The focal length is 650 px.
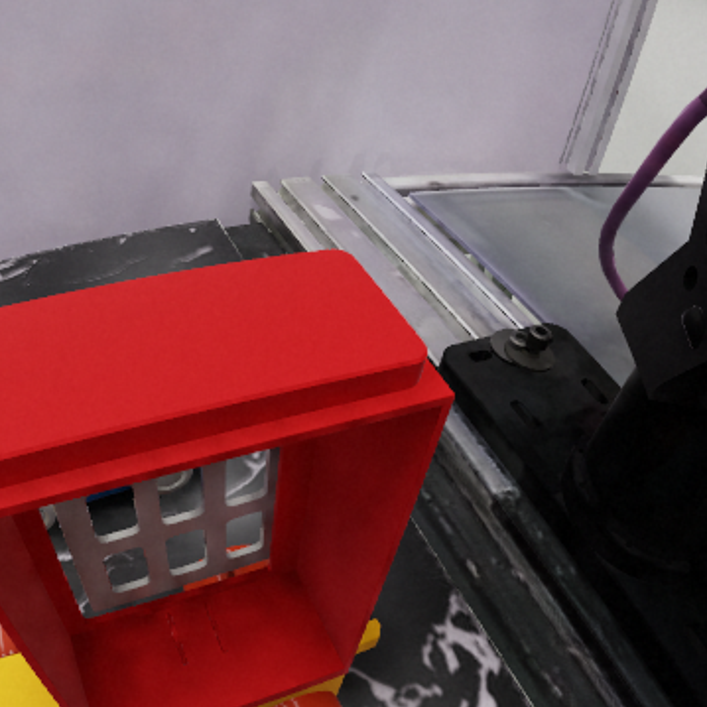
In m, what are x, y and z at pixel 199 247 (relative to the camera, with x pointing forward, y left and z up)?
(0.328, 0.079, 0.056)

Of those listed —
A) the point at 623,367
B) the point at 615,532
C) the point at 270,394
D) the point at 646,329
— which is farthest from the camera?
the point at 623,367

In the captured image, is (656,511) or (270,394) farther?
(656,511)

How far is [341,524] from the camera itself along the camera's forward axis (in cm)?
12.3

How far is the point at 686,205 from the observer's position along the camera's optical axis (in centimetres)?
50.7

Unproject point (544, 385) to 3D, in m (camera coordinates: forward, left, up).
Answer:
(0.263, -0.080, -0.012)

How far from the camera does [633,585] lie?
193 mm

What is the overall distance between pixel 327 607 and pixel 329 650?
0.012m

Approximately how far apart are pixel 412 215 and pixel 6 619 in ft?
1.160

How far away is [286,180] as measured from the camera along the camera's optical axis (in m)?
0.406

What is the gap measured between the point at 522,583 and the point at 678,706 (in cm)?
7.5

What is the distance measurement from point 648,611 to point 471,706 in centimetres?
6.9

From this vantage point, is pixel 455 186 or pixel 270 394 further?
pixel 455 186

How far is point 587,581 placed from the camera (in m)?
0.207

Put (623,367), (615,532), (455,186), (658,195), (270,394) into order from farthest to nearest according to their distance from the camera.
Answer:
1. (658,195)
2. (455,186)
3. (623,367)
4. (615,532)
5. (270,394)

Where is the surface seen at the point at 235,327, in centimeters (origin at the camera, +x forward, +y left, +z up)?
(7.8, 1.4, 0.3)

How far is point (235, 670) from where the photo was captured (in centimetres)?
13.5

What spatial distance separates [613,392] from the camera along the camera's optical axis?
26.5 centimetres

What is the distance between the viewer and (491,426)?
0.801ft

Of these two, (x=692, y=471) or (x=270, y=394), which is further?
(x=692, y=471)

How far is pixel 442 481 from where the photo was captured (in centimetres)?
25.7

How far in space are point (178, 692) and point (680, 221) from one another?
19.60 inches
